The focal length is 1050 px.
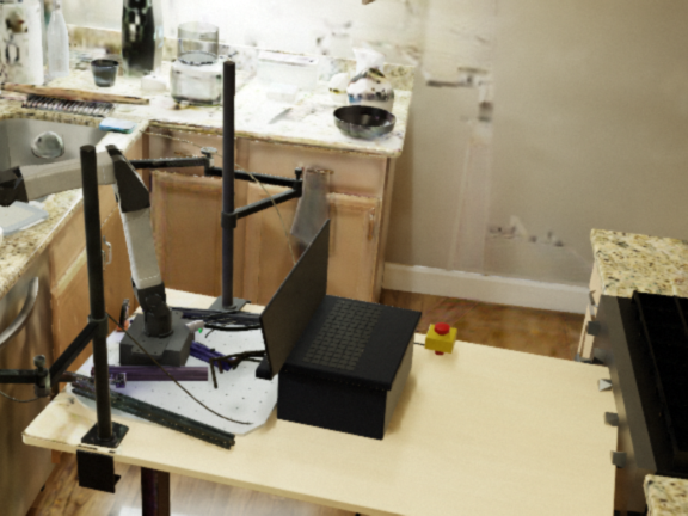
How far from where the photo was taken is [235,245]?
392.5 cm

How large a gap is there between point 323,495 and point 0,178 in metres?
0.905

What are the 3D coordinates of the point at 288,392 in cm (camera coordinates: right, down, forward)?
(-11.9, 28.9, 226.0)

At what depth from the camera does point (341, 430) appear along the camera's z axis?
226.7 centimetres

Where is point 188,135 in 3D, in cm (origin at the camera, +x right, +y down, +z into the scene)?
(-55.1, -43.3, 372.9)

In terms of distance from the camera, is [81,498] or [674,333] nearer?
[674,333]

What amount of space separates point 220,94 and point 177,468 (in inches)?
77.91

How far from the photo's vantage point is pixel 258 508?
3290 mm

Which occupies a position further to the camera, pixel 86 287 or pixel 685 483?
pixel 86 287

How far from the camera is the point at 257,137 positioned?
3651 millimetres

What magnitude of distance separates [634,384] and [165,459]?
1072 millimetres

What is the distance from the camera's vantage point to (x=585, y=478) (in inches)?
85.47

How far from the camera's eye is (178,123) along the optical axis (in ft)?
12.038

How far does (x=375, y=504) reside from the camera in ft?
6.780

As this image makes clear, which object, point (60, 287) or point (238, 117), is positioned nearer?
point (60, 287)

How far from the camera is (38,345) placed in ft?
9.641

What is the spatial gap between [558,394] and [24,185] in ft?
4.177
